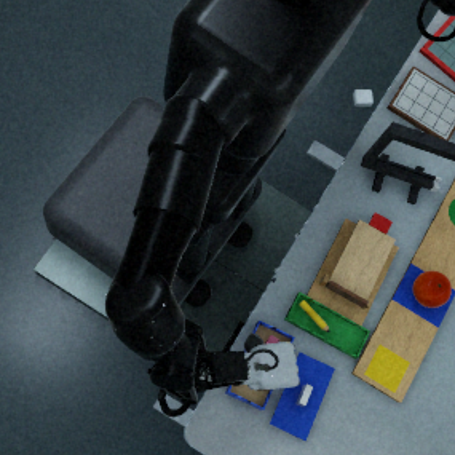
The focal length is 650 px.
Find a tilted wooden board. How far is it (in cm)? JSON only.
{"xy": [344, 272], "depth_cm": 128.0}
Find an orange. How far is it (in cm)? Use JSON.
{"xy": [439, 291], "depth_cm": 126.2}
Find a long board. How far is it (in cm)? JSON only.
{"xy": [382, 366], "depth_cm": 127.8}
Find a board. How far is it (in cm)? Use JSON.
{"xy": [447, 110], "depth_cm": 142.2}
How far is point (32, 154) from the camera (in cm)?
201.3
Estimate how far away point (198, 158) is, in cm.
83.7
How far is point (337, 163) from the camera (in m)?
2.118
